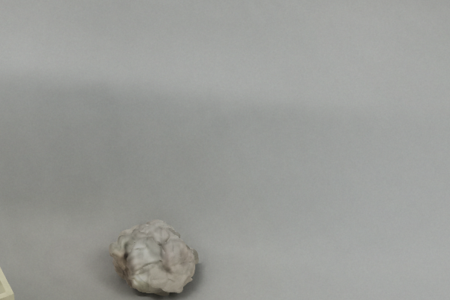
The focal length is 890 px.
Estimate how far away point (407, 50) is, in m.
0.583
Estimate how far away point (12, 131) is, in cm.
50.1
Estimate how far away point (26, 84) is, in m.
0.533
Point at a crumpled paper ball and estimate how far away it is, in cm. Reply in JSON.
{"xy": [161, 265], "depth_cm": 40.4}
